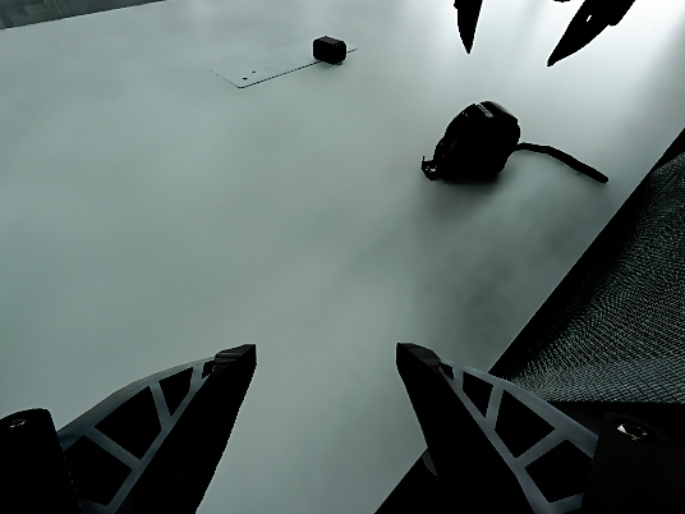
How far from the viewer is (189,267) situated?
344 millimetres

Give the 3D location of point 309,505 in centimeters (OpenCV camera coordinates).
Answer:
(-2.1, 15.7, 22.4)

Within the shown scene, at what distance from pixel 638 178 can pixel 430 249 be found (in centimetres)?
32.5

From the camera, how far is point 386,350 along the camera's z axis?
0.968 feet

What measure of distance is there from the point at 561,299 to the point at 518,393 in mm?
382

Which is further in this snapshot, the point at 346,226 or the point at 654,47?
the point at 654,47

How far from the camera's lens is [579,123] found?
22.11 inches

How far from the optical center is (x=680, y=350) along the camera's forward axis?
0.605 ft

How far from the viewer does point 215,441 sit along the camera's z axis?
3.32 inches

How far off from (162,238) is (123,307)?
87 millimetres

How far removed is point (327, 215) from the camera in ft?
1.317

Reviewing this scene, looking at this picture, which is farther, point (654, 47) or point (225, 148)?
point (654, 47)

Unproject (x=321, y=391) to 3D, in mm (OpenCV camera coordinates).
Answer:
(-17, 103, 271)

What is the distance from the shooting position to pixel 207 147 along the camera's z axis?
1.589 feet

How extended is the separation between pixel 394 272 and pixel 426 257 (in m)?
0.041

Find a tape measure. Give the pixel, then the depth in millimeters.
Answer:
[463,154], 425 millimeters

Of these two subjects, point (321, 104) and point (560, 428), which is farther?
point (321, 104)

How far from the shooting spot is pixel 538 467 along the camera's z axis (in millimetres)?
62
